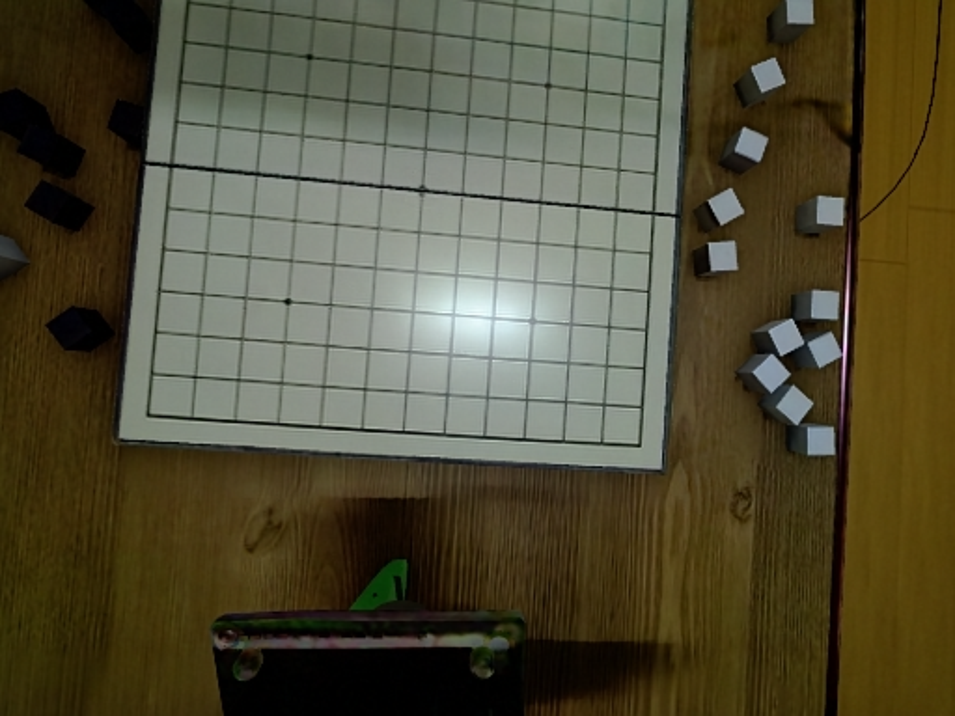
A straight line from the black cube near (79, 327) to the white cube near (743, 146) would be 248 millimeters long.
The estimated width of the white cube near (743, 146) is 14 millimeters.
